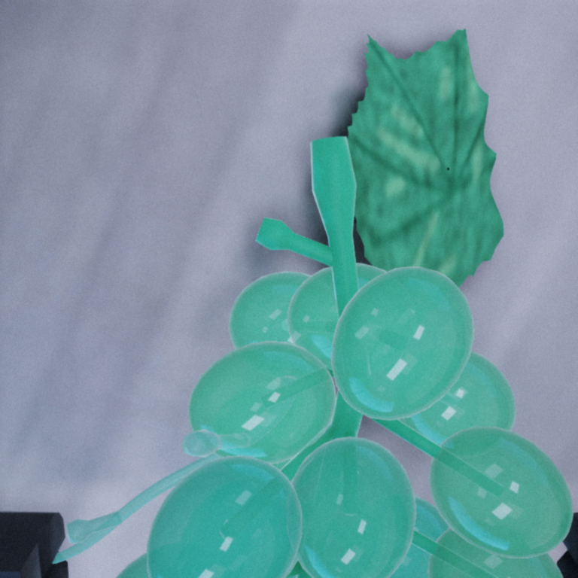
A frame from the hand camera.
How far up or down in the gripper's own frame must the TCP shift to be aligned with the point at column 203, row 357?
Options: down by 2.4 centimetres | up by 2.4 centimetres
up by 2.4 centimetres
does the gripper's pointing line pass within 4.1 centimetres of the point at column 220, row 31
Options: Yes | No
No
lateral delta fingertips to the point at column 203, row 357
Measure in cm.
left by 1.9 centimetres
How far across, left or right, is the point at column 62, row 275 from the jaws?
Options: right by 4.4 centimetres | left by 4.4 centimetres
left by 4.4 centimetres
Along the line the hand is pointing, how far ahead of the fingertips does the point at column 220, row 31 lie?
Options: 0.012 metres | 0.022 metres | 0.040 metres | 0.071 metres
0.022 metres
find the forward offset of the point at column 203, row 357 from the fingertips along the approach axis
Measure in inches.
0.9 inches
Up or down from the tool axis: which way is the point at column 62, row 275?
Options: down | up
up
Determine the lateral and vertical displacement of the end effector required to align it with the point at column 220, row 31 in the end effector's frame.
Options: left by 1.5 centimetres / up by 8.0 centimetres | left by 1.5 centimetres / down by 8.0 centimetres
left by 1.5 centimetres / up by 8.0 centimetres
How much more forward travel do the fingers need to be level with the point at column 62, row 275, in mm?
22 millimetres
